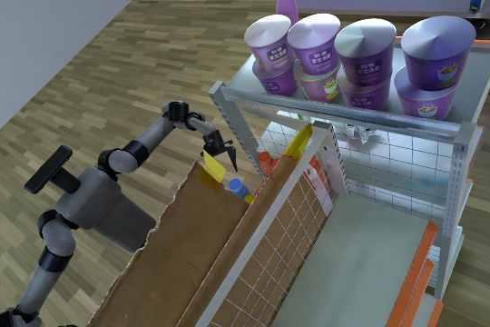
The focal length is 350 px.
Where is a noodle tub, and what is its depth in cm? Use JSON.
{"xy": [361, 46], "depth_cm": 79.2}
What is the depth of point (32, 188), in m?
1.088
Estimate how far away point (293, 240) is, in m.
1.108
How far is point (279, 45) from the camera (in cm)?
94.4
